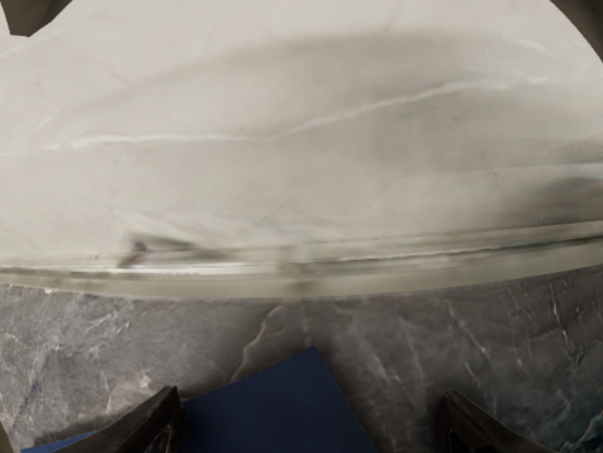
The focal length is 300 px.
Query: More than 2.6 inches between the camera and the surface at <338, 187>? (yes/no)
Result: Yes.
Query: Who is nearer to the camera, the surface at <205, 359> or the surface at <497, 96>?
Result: The surface at <497, 96>.
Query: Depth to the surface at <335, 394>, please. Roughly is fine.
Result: 4 inches.
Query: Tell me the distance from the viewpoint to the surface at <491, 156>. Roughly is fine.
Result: 4 inches.
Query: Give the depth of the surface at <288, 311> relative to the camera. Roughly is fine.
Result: 5 inches.
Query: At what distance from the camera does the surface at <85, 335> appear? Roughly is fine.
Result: 5 inches.
